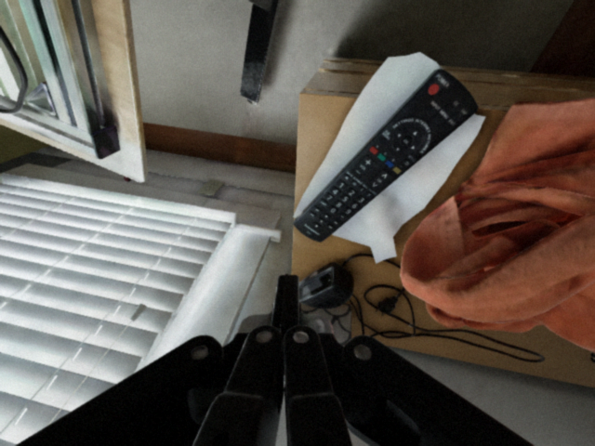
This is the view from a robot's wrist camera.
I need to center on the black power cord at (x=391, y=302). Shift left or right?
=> Right.
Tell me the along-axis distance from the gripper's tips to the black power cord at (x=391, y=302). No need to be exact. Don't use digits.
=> Twenty-two centimetres.
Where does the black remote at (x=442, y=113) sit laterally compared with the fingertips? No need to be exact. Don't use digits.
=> Right: thirteen centimetres.
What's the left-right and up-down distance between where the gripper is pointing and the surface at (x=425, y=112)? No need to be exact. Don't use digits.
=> Right: eleven centimetres / up: ten centimetres.
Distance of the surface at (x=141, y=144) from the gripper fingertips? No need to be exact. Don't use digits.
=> Thirty-five centimetres.
